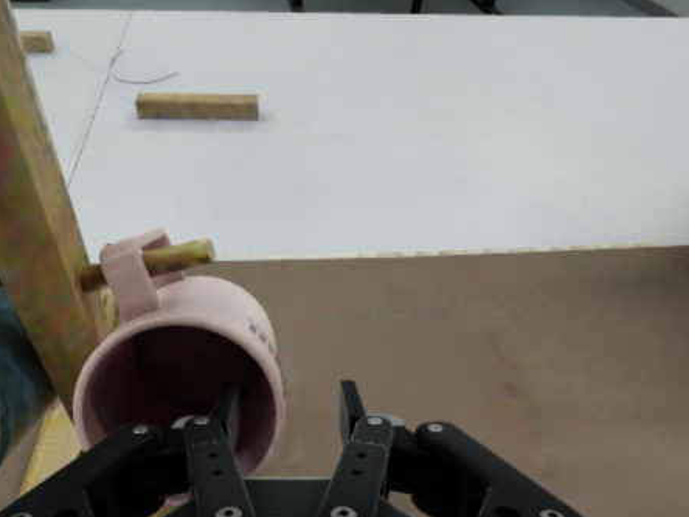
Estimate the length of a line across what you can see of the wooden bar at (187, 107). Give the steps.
Real size ≈ 17.5 cm
Edges: (136, 107), (258, 107)
Size in pixels = 258 − 136 = 122 px
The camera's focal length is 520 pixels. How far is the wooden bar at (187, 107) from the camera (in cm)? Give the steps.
Depth = focal length × real size / size in pixels = 520 × 17.5 / 122 = 74.6 cm
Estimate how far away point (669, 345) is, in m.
0.496
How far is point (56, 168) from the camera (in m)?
0.175
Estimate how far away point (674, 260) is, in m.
0.583
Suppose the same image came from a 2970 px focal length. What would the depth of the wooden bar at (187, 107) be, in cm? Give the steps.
Depth = focal length × real size / size in pixels = 2970 × 17.5 / 122 = 426.0 cm
